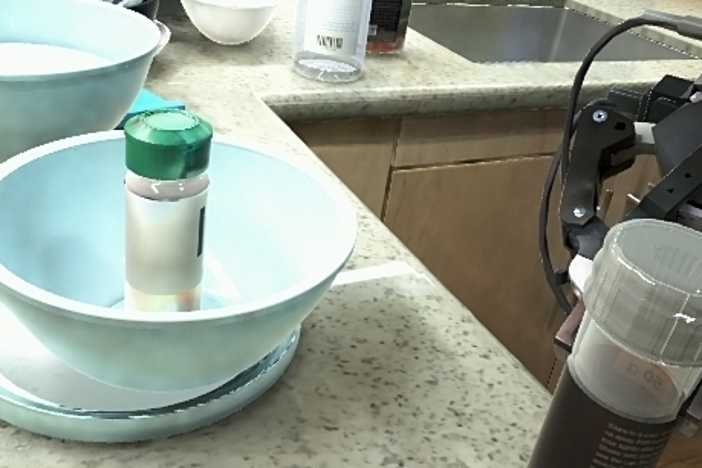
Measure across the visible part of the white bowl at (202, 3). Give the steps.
True size: about 10.3 cm
Edge pixels: (183, 6), (270, 18)
Apparent size = sqrt((270 - 183)^2 + (18 - 6)^2) = 88 px
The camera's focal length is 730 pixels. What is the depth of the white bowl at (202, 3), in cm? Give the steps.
Distance from the camera = focal length * true size / apparent size = 730 * 10.3 / 88 = 85.4 cm
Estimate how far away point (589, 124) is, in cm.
30.9
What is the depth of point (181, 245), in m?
0.352
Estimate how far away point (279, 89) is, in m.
0.775
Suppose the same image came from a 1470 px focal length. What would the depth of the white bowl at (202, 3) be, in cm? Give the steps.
Distance from the camera = focal length * true size / apparent size = 1470 * 10.3 / 88 = 172.1 cm
